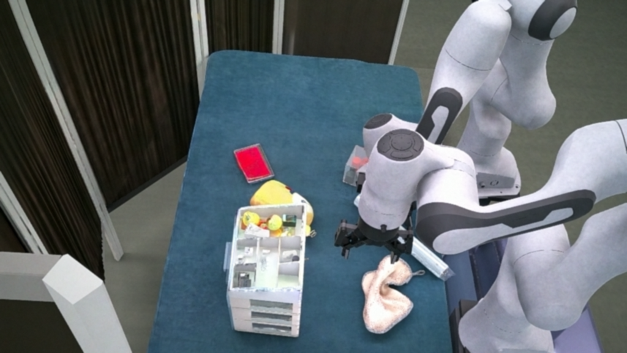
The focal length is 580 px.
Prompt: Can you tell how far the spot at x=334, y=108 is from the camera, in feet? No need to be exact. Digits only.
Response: 6

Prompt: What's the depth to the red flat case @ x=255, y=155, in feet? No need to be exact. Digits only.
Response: 5

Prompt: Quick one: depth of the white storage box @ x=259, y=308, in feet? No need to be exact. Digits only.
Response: 4

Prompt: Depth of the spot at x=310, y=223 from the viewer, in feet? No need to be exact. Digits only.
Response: 5

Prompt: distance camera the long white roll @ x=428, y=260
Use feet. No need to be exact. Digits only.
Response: 5

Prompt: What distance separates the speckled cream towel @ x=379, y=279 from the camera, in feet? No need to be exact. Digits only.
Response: 5

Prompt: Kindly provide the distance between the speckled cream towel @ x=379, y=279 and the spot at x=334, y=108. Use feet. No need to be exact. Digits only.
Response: 2

